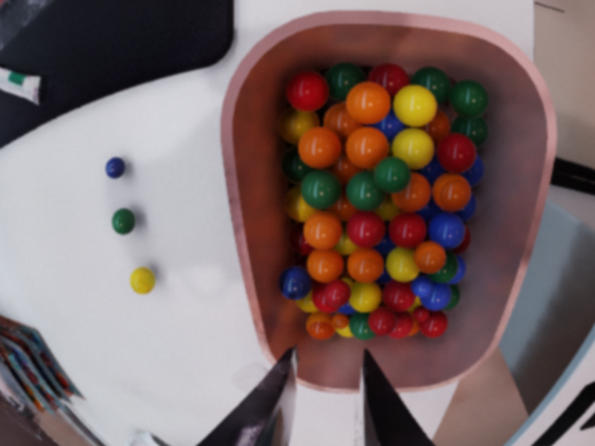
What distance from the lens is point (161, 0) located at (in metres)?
0.120

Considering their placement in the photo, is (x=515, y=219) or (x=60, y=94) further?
(x=60, y=94)

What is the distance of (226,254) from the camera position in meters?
0.177

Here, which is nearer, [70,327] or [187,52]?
[187,52]

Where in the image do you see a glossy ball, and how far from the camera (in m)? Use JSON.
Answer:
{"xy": [360, 222], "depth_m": 0.124}

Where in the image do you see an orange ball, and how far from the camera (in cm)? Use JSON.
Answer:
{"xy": [332, 259], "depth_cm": 13.4}

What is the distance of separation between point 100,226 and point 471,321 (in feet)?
0.798

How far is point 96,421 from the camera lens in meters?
0.343

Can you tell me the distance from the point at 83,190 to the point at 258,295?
0.154 metres

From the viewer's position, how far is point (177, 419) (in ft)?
0.909

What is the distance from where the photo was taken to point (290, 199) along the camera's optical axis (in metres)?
0.137

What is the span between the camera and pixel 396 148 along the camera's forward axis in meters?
0.112

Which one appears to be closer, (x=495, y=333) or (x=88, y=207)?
(x=495, y=333)

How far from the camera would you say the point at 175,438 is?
0.304 m

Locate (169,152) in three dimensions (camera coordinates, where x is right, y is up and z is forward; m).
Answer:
(-0.073, 0.040, 0.157)

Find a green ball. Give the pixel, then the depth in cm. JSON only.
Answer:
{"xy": [321, 182], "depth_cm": 11.9}

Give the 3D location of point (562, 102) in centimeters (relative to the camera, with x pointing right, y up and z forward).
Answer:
(84.3, 44.9, 66.5)

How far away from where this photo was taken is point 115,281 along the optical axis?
7.90 inches

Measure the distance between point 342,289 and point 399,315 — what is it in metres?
0.039
